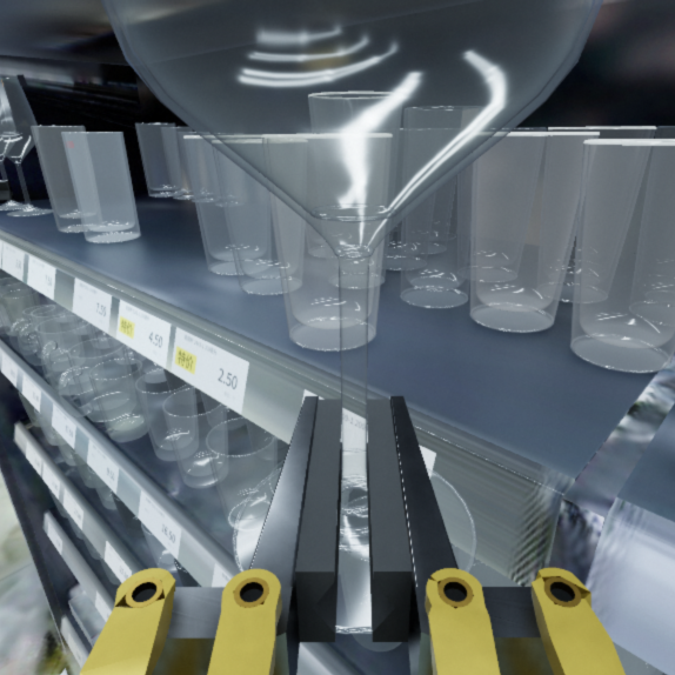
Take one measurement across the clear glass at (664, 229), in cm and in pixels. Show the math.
Real span ≈ 12.9 cm
Edge pixels: (653, 372), (672, 138)
Span in the image = sqrt((672 - 653)^2 + (372 - 138)^2) = 235 px
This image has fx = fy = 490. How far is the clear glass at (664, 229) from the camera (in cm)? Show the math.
Depth = focal length * real span / span in the image = 490 * 12.9 / 235 = 26.9 cm
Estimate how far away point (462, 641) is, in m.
0.076
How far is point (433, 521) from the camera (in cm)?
10.6
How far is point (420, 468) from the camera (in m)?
0.123
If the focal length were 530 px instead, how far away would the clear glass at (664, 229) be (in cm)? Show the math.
Depth = focal length * real span / span in the image = 530 * 12.9 / 235 = 29.1 cm
